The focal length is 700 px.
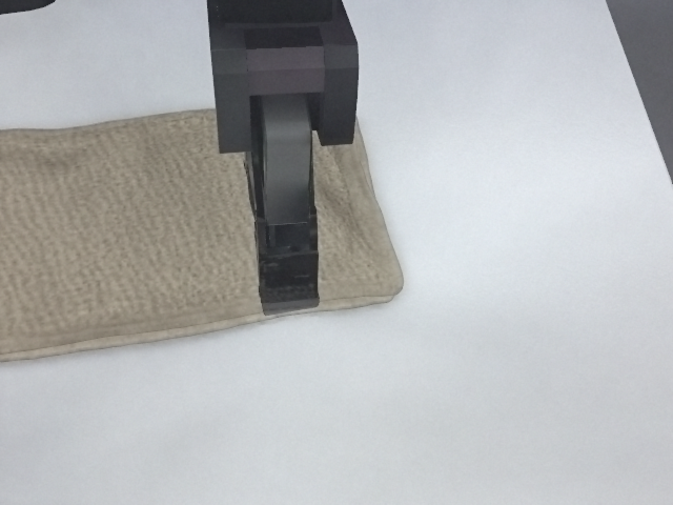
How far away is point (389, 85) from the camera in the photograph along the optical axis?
539mm

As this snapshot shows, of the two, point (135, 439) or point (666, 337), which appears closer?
point (135, 439)

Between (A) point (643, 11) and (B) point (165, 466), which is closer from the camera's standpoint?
(B) point (165, 466)

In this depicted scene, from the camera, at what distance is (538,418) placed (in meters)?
0.437

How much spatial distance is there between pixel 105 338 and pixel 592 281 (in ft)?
1.063

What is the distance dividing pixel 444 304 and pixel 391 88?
179mm

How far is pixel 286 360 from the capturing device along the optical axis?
43.9 cm

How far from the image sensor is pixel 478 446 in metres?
0.426

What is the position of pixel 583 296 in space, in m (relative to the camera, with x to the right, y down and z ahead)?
(0.168, 0.030, 0.476)

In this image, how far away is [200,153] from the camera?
1.620 feet

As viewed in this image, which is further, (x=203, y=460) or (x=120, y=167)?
(x=120, y=167)

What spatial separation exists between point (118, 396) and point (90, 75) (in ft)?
0.804

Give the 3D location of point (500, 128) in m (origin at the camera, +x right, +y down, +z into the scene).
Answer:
(0.124, -0.094, 0.531)

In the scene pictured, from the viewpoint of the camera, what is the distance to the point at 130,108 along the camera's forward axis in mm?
510

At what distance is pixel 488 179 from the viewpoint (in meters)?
0.510

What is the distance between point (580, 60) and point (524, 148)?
106mm

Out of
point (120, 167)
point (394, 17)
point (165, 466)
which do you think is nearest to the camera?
point (165, 466)

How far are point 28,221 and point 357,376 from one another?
0.778 feet

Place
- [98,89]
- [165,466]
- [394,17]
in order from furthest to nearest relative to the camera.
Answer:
1. [394,17]
2. [98,89]
3. [165,466]

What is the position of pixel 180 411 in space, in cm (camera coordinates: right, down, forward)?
(-9.4, 9.6, 41.9)

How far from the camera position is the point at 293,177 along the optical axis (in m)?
0.281

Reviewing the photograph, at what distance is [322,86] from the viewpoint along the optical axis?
0.263 m

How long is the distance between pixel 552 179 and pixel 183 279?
10.82 inches
